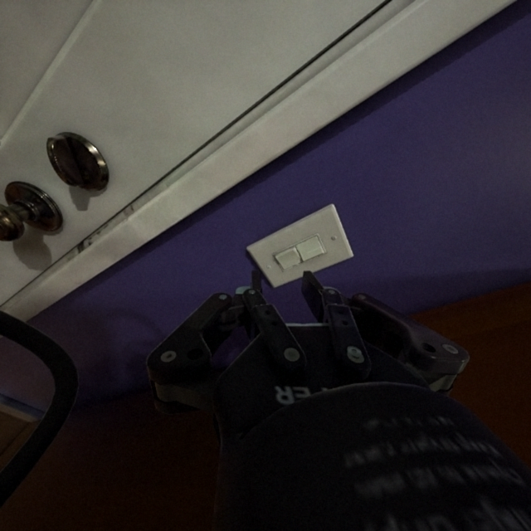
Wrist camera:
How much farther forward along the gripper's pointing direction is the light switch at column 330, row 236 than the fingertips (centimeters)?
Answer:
Projected onto the approach axis, the distance from the fingertips to the light switch at column 330, row 236 comes to 7.9 cm.
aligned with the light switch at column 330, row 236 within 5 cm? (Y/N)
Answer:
N.
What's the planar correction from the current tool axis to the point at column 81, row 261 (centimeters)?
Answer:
The in-plane displacement from the gripper axis to the point at column 81, row 261 amounts to 27.6 cm left and 2.3 cm down.
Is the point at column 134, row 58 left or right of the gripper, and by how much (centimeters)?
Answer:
The sideways correction needed to align the end effector with the point at column 134, row 58 is 12.7 cm left.
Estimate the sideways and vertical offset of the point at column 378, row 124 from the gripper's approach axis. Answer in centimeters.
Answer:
In gripper coordinates, pointing the fingers straight at the point at column 378, row 124 calls for a shift of 10.4 cm right and 13.6 cm up.
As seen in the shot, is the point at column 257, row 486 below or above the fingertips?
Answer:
The point at column 257, row 486 appears below the fingertips in the shot.
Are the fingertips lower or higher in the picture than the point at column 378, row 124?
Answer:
In the picture, the fingertips appear lower than the point at column 378, row 124.
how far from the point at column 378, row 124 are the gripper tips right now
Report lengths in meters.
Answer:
The point at column 378, row 124 is located 0.182 m from the end effector's fingertips.
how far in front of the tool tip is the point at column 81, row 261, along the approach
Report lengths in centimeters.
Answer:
The approach depth from the fingertips to the point at column 81, row 261 is about 13.4 cm.
